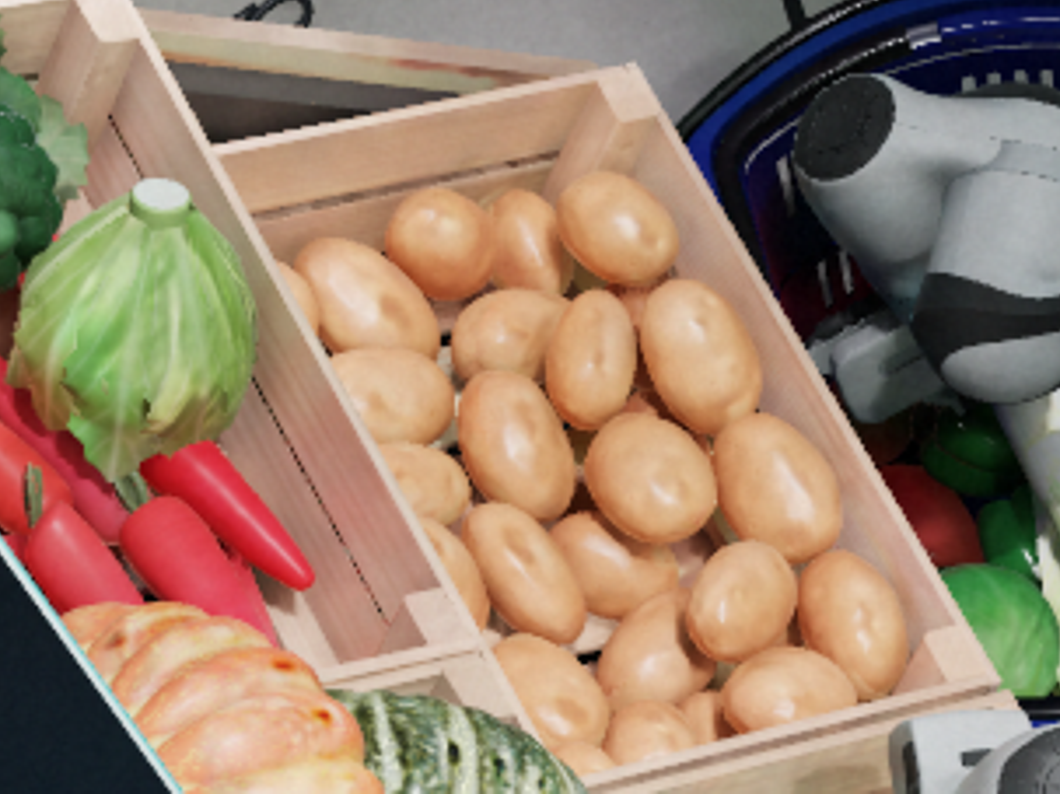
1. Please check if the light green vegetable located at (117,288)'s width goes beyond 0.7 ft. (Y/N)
N
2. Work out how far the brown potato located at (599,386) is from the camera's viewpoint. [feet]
~14.7 ft
